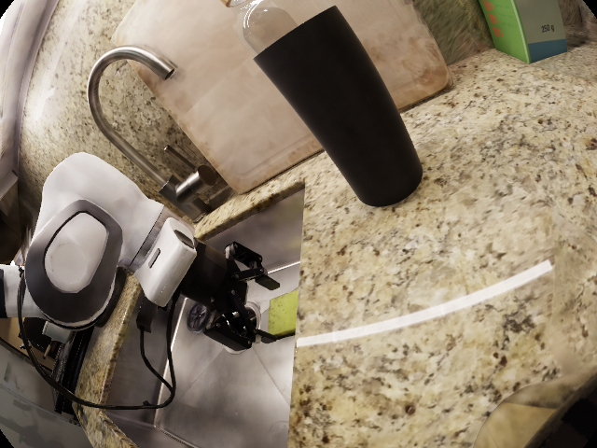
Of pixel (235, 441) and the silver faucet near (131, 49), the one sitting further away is pixel (235, 441).
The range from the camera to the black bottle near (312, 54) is 12 cm.
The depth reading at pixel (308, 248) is 24 cm.
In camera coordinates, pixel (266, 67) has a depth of 14 cm.
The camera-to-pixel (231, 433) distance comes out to 30 cm.
